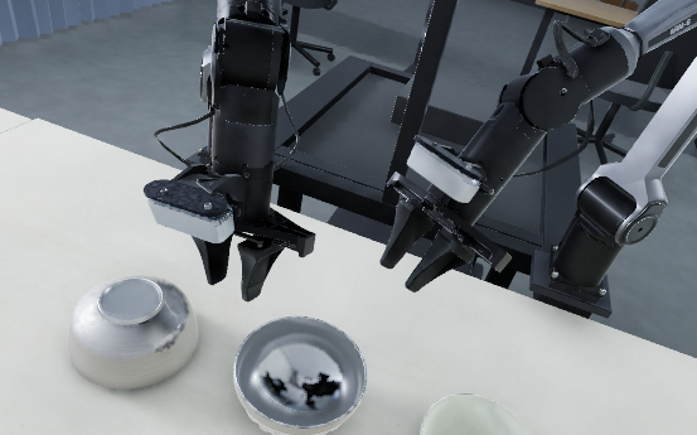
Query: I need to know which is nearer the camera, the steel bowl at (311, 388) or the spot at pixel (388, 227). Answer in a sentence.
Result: Pretty sure it's the steel bowl at (311, 388).
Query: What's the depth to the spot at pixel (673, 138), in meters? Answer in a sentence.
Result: It's roughly 0.597 m from the lens.
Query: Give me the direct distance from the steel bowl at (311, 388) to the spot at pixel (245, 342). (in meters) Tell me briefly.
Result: About 0.098 m.
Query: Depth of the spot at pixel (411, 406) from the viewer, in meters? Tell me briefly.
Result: 0.563 m from the camera.
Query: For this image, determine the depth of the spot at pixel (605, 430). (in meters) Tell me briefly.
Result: Looks like 0.584 m.
